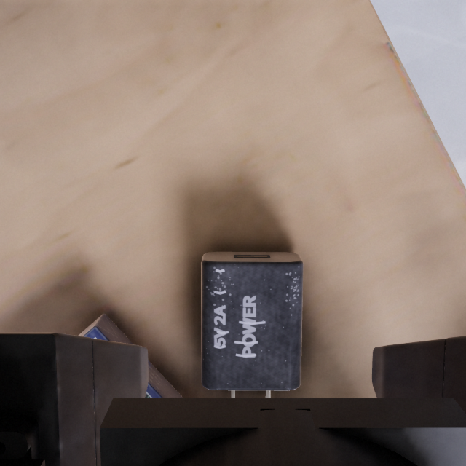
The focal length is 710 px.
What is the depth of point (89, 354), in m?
0.143
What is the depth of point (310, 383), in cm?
26.7
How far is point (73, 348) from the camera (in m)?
0.134
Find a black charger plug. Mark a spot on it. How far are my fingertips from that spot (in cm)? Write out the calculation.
Where the fingertips would meet: at (260, 361), depth ≈ 19.8 cm
Black charger plug: at (262, 320), depth ≈ 24.0 cm
Forward = object depth - fingertip depth = 24.0 - 19.8 = 4.2 cm
Right of the fingertips ≈ 0.2 cm
Down from the fingertips ≈ -0.6 cm
Distance = √(forward² + right² + down²) = √(4.2² + 0.2² + (-0.6)²) = 4.2 cm
